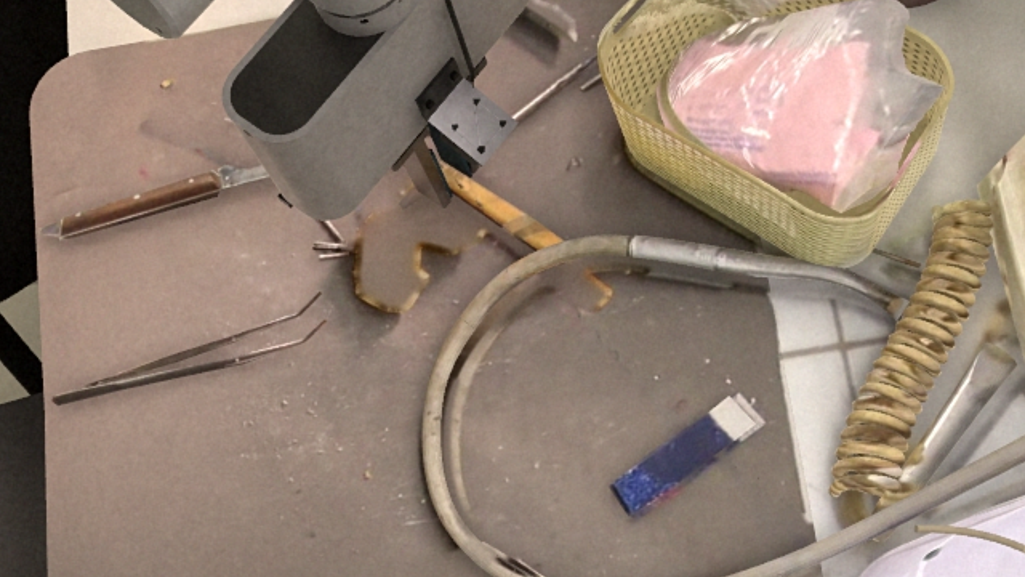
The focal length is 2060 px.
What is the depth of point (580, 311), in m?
1.046
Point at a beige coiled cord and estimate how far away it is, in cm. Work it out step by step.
Location: (958, 246)
Opposite edges: (858, 491), (973, 200)
Size in the image = √((973 − 858)² + (491 − 200)²) = 313 px
Physical size ≈ 15.8 cm
Depth = focal length × physical size / size in the image = 2060 × 15.8 / 313 = 104.0 cm
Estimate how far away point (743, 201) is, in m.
1.010
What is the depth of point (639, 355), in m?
1.031
